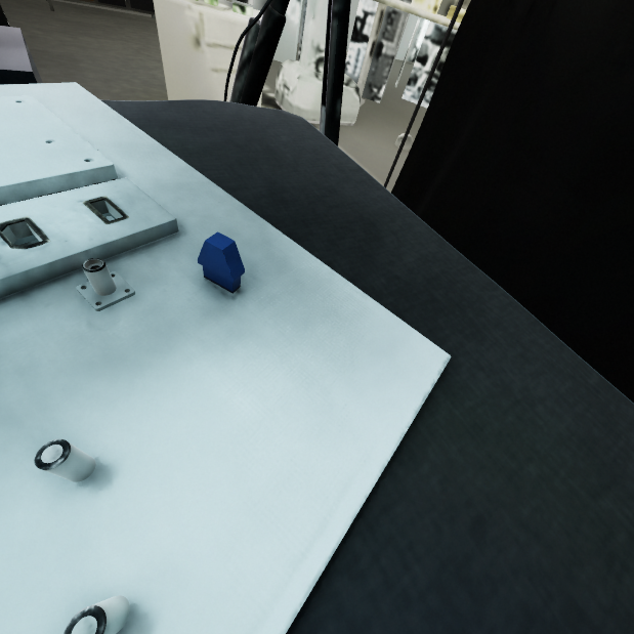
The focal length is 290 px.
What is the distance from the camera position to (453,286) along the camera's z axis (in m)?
0.20

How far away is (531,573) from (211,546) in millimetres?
115

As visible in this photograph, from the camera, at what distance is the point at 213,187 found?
0.20 metres

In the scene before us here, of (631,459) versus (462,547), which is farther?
(631,459)

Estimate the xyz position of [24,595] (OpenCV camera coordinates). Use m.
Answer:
(-0.074, 0.071, 0.072)

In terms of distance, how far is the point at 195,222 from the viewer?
0.18 metres

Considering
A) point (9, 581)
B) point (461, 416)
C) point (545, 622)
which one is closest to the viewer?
point (9, 581)

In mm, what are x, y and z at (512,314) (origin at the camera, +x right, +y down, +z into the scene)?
(132, -1, 194)

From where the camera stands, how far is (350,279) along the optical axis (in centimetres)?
18.4

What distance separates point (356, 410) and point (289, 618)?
67mm

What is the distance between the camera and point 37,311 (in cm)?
12.0

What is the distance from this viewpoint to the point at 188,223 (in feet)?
0.57

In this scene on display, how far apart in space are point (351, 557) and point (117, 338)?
0.12 metres

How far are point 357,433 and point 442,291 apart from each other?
123 millimetres

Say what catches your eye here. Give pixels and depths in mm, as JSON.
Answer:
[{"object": "small blue angular peg", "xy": [219, 246], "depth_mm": 129}]

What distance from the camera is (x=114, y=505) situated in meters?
0.09

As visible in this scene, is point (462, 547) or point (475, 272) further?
point (475, 272)

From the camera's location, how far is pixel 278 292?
0.15 m
